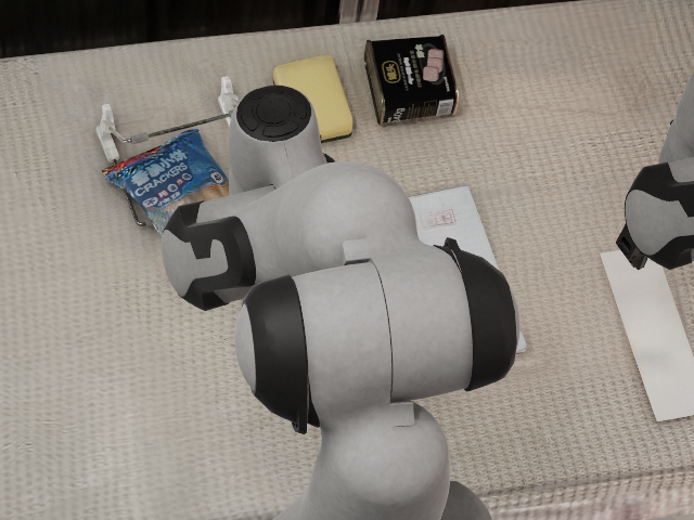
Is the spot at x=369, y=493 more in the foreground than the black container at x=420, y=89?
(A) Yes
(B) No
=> (A) Yes
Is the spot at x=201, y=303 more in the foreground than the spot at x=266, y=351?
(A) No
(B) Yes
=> (A) No
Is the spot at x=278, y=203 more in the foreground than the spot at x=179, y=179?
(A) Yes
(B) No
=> (A) Yes
